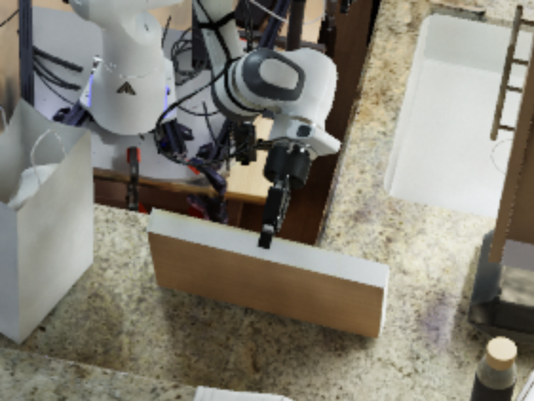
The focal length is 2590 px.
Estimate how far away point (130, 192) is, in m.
4.95
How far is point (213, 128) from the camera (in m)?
5.05
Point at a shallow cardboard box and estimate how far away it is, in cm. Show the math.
Pixel: (286, 291)
Endpoints: (148, 244), (385, 302)
Size in pixels = √((385 − 148)² + (302 − 244)²) = 244 px
Real size ≈ 41.6 cm
Distance from the camera = focal length × real size ÷ size in pixels = 2590 × 41.6 ÷ 244 = 441.6 cm
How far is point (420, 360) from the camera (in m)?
4.64
